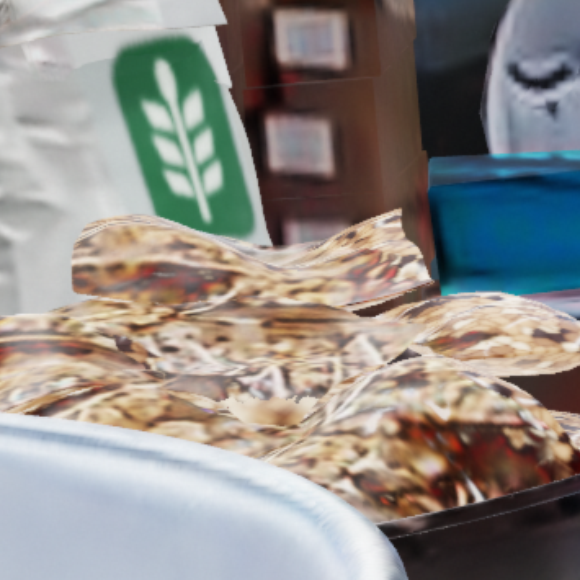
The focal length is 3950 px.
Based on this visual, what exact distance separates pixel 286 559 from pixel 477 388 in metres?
0.262

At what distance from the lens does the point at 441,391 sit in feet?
3.720

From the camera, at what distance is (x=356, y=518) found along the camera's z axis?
852 mm

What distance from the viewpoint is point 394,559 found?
81.4 centimetres

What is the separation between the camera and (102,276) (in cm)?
123.3

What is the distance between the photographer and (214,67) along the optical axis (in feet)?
6.840

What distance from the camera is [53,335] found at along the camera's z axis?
1188 mm

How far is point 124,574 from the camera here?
3.153 ft

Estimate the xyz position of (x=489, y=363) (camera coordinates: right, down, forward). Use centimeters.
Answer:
(6.1, 2.3, 121.1)

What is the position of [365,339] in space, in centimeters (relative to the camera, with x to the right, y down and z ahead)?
(2.3, 1.5, 119.5)

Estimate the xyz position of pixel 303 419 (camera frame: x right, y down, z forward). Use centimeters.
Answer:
(0.4, 3.9, 119.2)

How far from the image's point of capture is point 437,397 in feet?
3.717

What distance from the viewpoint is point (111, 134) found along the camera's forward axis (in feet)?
6.629
